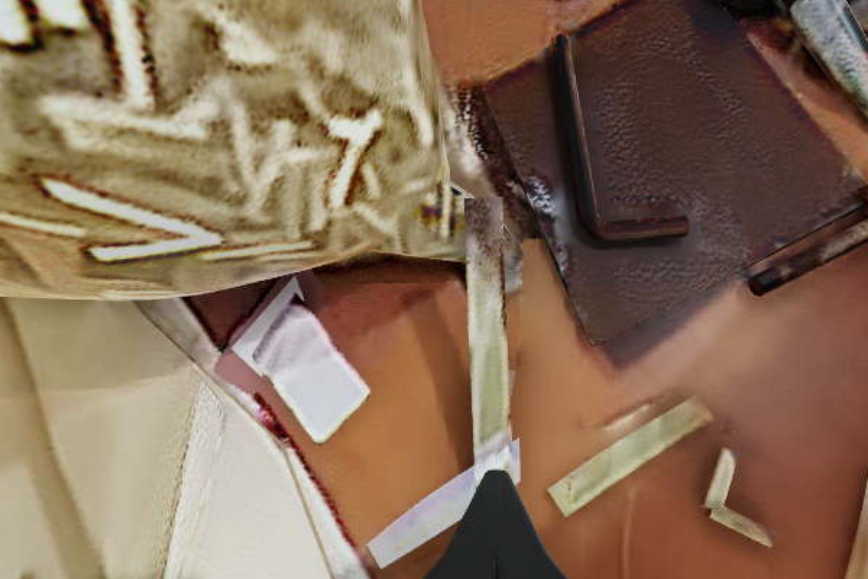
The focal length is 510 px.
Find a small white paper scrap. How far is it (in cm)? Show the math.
Location: (333, 381)
Opposite edges: (263, 311), (352, 414)
Size in the image = sqrt((352 - 263)^2 + (414 - 311)^2) = 136 px
Actual size ≈ 4.0 cm
Depth = focal length * actual size / size in the image = 510 * 4.0 / 136 = 15.0 cm
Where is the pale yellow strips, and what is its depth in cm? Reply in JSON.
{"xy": [478, 241], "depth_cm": 11.3}
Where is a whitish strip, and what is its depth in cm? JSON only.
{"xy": [384, 544], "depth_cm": 12.8}
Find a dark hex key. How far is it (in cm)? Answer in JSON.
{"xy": [585, 184], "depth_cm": 14.3}
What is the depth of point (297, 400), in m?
0.137
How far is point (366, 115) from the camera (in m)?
0.093
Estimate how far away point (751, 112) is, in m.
0.155
